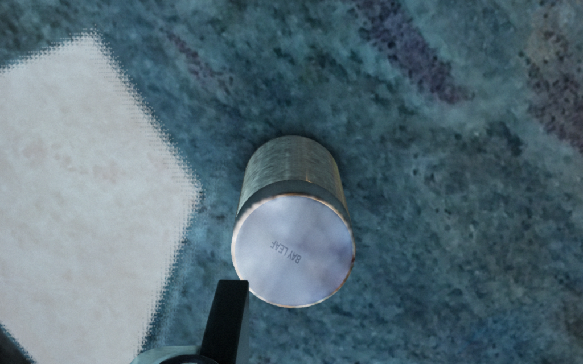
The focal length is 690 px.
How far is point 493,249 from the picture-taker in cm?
34.4

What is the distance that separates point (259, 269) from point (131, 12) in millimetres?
136

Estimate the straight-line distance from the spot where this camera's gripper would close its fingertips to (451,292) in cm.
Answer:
19.2

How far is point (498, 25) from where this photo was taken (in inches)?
12.19

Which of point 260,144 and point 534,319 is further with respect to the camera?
point 534,319

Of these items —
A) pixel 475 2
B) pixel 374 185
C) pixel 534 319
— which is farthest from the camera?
pixel 534 319

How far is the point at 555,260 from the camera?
34.6cm

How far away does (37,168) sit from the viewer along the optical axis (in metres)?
0.330

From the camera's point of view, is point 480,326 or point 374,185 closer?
point 374,185

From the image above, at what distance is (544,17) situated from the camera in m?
0.309

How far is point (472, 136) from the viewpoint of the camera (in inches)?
12.82

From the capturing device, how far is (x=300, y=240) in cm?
24.4

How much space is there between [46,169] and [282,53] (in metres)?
0.126

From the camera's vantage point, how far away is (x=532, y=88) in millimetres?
319

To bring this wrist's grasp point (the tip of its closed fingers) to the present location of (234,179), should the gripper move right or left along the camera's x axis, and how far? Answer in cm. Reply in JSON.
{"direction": "left", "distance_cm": 5.8}

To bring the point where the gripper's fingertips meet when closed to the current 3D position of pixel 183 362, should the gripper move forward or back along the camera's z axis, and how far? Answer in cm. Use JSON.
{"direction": "back", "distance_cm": 5.5}

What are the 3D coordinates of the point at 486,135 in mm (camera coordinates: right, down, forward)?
(92, -22, 325)

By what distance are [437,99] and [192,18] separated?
118mm

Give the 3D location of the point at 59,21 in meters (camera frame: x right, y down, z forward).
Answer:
(-0.103, -0.071, 0.308)

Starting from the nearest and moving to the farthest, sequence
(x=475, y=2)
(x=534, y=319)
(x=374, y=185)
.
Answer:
(x=475, y=2) → (x=374, y=185) → (x=534, y=319)

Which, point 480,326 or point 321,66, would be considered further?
point 480,326

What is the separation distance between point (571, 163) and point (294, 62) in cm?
14.1

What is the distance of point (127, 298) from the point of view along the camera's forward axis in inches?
13.84

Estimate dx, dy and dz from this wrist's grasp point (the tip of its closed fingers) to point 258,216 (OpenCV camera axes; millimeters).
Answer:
(-42, -17, 74)

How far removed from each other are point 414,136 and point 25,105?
18.2cm

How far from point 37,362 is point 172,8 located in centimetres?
19.8

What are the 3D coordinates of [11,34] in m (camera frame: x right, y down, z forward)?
(-0.125, -0.066, 0.310)
